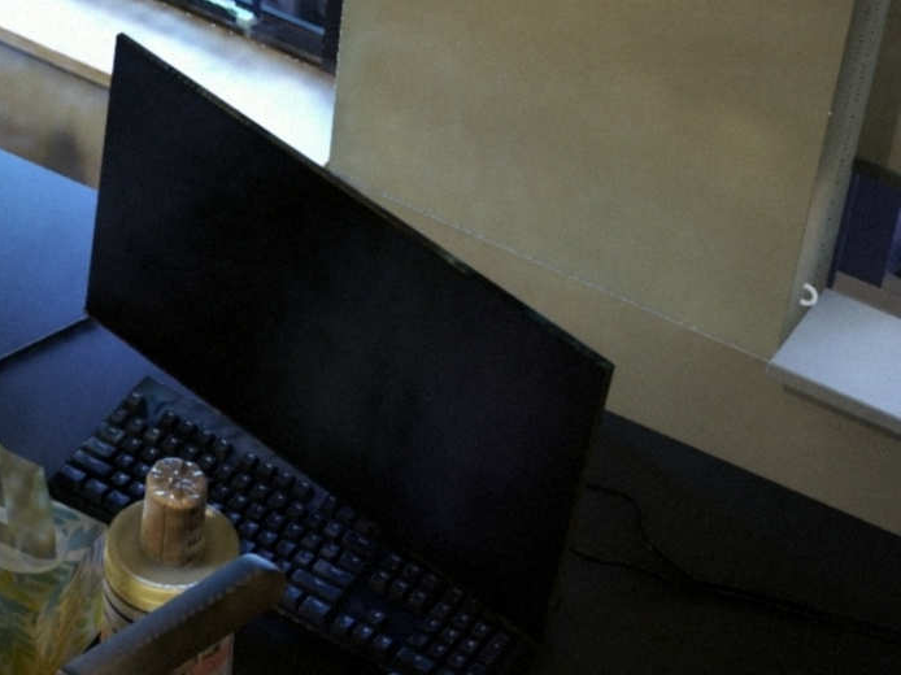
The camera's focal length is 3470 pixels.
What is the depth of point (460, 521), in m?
2.84
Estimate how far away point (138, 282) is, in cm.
301.5
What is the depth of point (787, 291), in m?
3.12
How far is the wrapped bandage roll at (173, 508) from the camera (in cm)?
277.0
